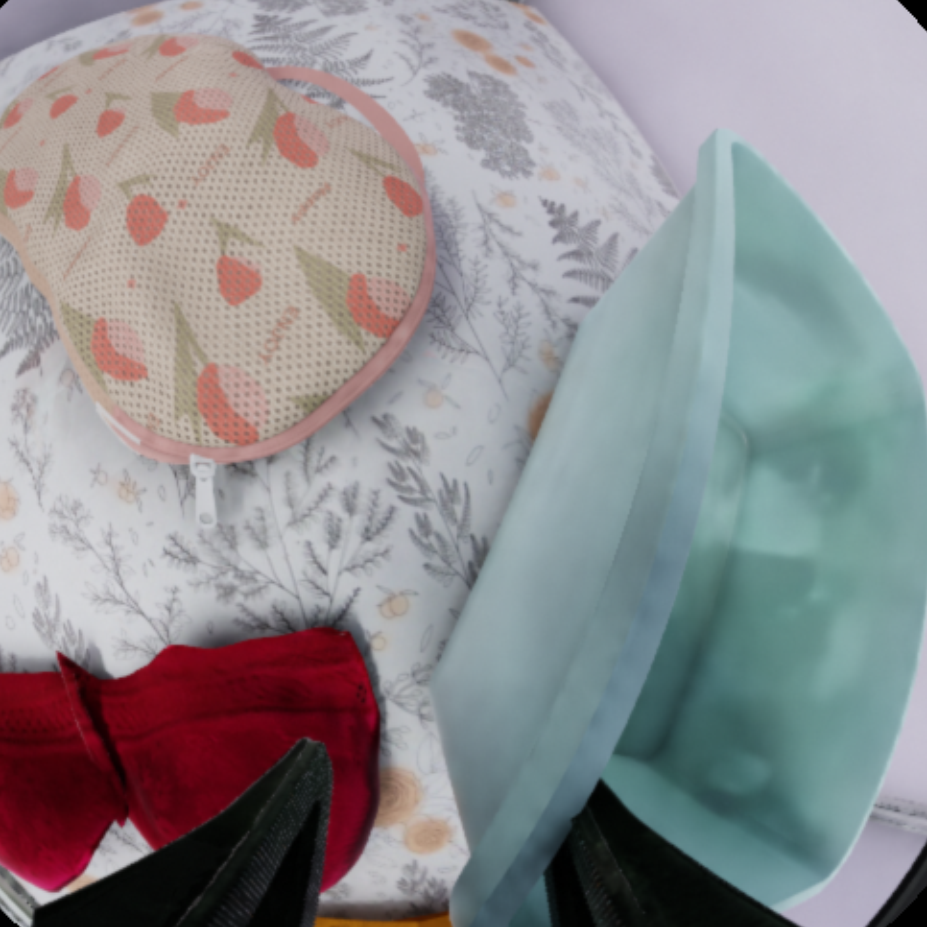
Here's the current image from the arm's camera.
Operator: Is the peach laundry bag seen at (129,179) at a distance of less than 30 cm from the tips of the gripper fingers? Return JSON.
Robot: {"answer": true}
